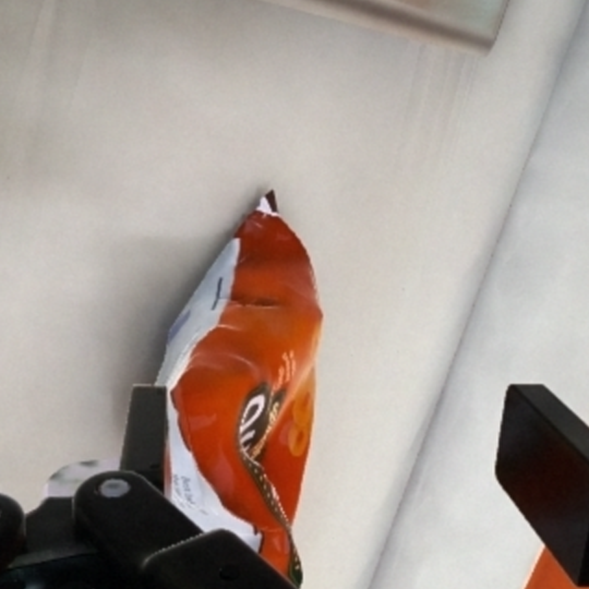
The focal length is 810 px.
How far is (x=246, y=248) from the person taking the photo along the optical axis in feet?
0.992

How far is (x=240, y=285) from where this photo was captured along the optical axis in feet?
0.955

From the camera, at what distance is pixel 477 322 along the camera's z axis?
0.600 metres

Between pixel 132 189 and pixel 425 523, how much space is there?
0.467 meters

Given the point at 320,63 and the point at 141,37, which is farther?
the point at 320,63

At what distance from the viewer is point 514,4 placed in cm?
45.0

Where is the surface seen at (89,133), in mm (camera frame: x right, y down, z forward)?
(-59, -46, 229)

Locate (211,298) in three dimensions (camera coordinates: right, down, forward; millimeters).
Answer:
(-30, 1, 288)

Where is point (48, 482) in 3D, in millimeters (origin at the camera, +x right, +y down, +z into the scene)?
(-39, 30, 125)

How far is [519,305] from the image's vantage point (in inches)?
22.95

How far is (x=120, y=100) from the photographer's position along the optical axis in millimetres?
235

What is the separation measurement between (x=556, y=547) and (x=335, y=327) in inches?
10.88

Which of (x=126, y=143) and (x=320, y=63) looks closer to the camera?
(x=126, y=143)

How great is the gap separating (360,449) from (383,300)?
117 mm

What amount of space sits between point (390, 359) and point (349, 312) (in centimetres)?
8.7

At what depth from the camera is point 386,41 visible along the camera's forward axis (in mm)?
352

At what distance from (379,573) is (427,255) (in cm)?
30.8

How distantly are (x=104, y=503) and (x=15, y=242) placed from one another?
0.130m

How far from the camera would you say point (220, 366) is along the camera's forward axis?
0.764 feet

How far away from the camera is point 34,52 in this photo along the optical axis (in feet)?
0.665
